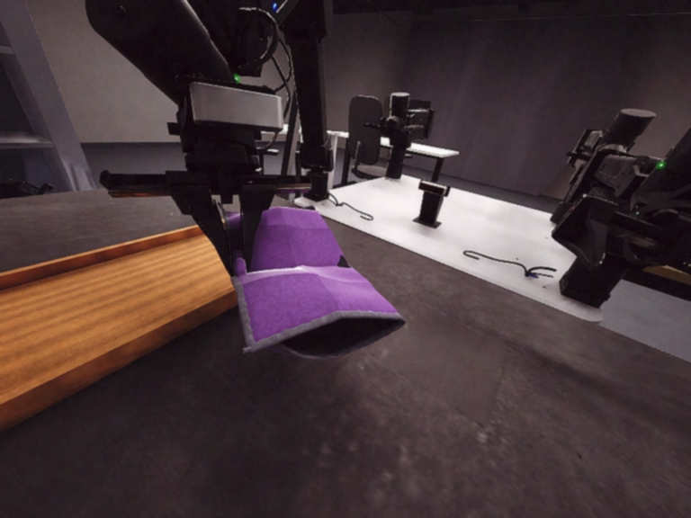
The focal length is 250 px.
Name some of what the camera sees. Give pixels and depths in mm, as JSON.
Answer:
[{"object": "wooden tray wall", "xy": [131, 344], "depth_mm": 231}]

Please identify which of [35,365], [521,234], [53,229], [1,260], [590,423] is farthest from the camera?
[521,234]

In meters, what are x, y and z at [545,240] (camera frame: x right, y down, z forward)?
(0.541, -0.050, 0.671)

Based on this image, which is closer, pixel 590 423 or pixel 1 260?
pixel 590 423

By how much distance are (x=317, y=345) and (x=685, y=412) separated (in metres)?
0.409

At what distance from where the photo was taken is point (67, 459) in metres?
0.172

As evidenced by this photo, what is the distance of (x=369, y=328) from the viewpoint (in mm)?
200

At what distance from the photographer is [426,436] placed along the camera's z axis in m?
0.214

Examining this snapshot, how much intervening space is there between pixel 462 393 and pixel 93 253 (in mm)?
486

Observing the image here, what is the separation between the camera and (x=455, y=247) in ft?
1.802

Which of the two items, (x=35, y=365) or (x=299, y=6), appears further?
(x=299, y=6)

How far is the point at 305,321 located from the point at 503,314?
34.5cm

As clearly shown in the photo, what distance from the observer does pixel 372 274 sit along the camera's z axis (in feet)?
1.382

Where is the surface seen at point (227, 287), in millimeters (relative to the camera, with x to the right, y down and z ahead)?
(-159, 38, 334)

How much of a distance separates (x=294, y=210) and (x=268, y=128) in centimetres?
13.2

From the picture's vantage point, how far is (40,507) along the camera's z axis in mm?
152

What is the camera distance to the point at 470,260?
506mm

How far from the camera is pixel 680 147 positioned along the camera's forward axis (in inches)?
10.53
